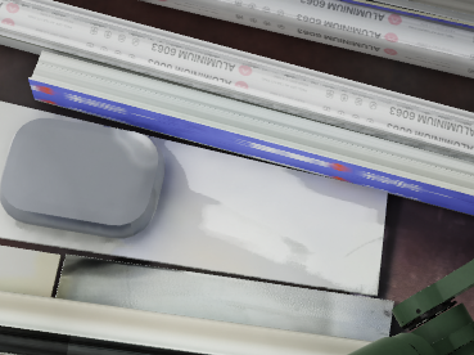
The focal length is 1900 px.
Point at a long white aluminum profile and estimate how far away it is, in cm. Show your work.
Position in the image: (72, 315)
Opposite edges: (123, 342), (128, 308)
Apparent span = √((128 - 123)² + (342 - 308)²) = 34 px
True span ≈ 4.1 cm
Depth = focal length × true span / apparent span = 1900 × 4.1 / 34 = 229.1 cm
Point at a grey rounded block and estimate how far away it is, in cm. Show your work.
Position in the image: (111, 205)
Opposite edges: (3, 165), (160, 191)
Apparent span = √((160 - 3)² + (191 - 165)²) = 159 px
True span ≈ 20.0 cm
Depth = focal length × true span / apparent span = 1900 × 20.0 / 159 = 239.0 cm
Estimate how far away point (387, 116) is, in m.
2.40
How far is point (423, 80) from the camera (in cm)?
248.3
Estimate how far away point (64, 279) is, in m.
2.37
